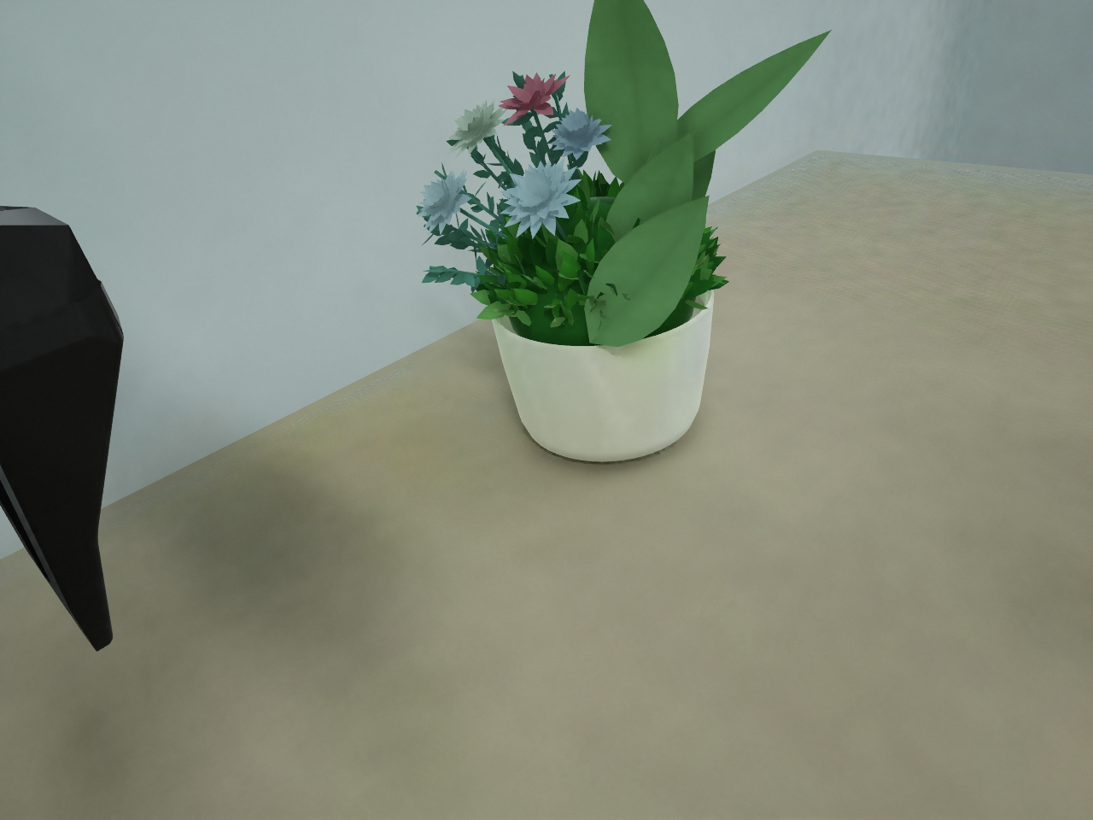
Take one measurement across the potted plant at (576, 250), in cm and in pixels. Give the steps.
Actual span ≈ 20.1 cm
Edges: (519, 415), (656, 24)
Span in the image = √((656 - 519)² + (415 - 24)²) = 414 px
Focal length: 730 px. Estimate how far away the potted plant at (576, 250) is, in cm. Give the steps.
Distance = focal length × actual span / span in the image = 730 × 20.1 / 414 = 35.4 cm
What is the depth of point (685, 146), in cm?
31.1
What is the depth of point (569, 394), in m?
0.37
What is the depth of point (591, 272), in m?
0.34
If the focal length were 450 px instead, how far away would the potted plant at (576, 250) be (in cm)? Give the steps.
Distance = focal length × actual span / span in the image = 450 × 20.1 / 414 = 21.8 cm
